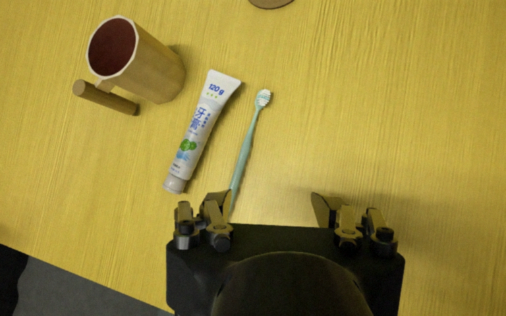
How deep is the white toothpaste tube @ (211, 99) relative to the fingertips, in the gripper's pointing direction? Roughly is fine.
17 cm.

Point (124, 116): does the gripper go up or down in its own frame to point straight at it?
Up.

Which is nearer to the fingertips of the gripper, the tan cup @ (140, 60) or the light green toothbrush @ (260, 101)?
The light green toothbrush.

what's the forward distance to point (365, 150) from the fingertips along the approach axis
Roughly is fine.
12 cm.

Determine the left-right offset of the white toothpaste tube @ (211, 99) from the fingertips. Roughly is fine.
7 cm left.

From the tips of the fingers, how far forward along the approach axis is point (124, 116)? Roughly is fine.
25 cm.

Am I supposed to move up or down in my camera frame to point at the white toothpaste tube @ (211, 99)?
Up.

